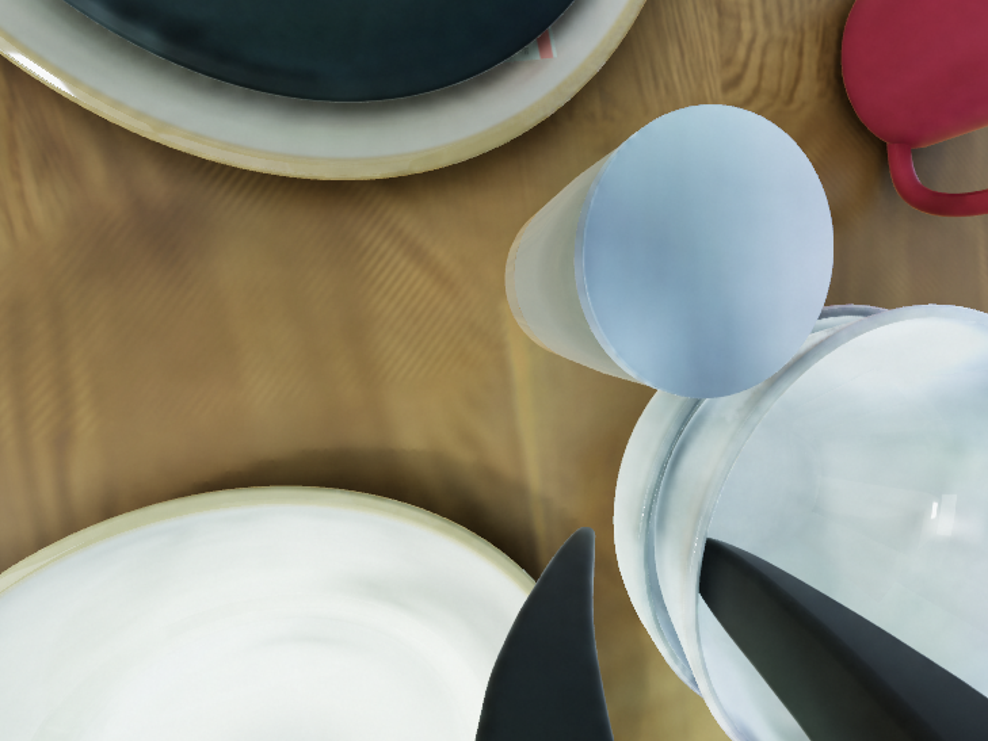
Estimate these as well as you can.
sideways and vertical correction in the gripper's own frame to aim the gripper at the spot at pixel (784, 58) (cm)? 7.4 cm to the right; 18.3 cm up
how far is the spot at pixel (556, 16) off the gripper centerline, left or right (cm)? 2.8 cm to the left
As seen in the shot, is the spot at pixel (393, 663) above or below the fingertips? below
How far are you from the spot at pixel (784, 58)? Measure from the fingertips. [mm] 222 mm
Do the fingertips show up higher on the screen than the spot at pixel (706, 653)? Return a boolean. true
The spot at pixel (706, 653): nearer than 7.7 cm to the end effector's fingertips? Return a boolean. true
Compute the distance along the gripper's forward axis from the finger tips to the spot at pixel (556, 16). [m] 0.040 m
